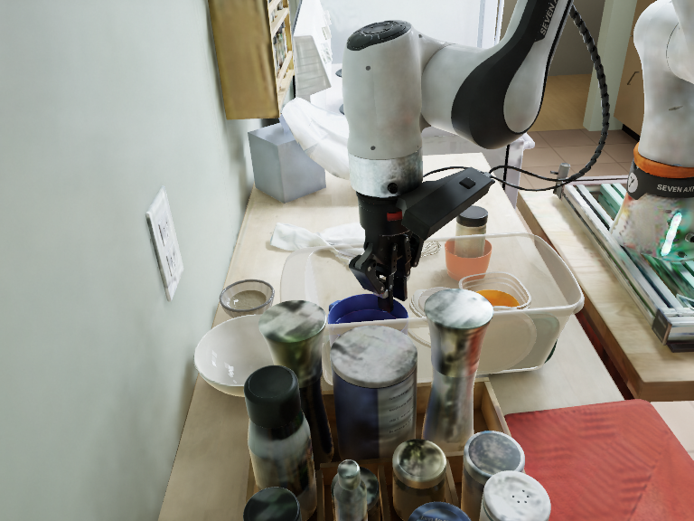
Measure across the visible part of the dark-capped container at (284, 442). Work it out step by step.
Real size ≈ 5.5 cm
Edges: (248, 447), (310, 440)
Size in the image = √((310 - 248)² + (447 - 440)²) = 62 px
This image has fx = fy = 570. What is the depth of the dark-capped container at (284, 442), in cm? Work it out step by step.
Distance = focal length × real size / size in the image = 570 × 5.5 / 62 = 50.6 cm
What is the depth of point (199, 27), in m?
0.882
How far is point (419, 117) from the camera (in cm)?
65.9
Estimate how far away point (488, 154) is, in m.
1.598
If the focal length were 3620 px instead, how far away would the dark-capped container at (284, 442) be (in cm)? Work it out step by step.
Distance = focal length × real size / size in the image = 3620 × 5.5 / 62 = 321.1 cm
